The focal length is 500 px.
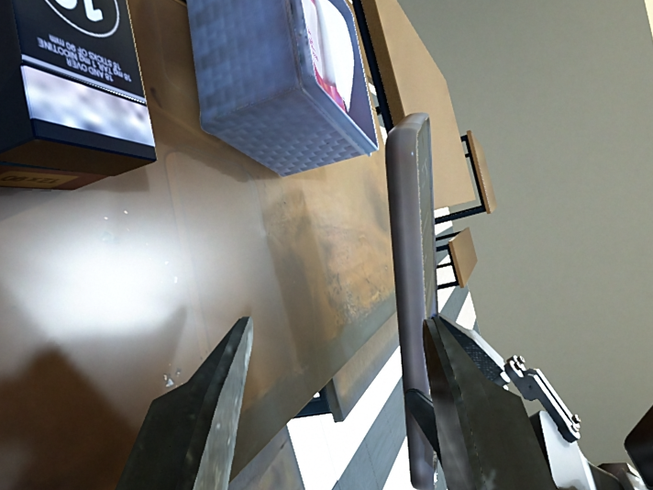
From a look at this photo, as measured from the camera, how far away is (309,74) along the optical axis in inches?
12.02

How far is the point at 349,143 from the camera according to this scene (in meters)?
0.388

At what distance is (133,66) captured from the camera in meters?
0.210

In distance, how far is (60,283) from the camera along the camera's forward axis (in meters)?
0.210

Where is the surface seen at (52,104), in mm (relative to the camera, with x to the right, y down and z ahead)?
(-88, -45, 168)

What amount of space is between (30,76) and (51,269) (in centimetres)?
8.0

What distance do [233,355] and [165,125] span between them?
233 mm

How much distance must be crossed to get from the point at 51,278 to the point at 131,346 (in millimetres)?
48

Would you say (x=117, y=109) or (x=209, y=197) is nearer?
(x=117, y=109)

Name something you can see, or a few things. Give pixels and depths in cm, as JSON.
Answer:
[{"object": "grey-blue tissue box", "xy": [231, 18], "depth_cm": 34.1}, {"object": "cigarette pack", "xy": [59, 1], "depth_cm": 18.2}]

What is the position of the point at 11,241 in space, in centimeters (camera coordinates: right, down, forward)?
(-12.0, -0.1, 19.6)

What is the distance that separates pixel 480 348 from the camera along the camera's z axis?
28.7 cm

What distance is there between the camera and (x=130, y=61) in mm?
209

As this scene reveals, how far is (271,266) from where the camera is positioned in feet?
1.248

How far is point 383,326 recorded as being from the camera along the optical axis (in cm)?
164.6

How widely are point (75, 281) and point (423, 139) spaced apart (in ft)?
0.530

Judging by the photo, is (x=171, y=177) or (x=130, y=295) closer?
(x=130, y=295)

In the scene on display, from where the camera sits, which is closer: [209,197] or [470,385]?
[470,385]
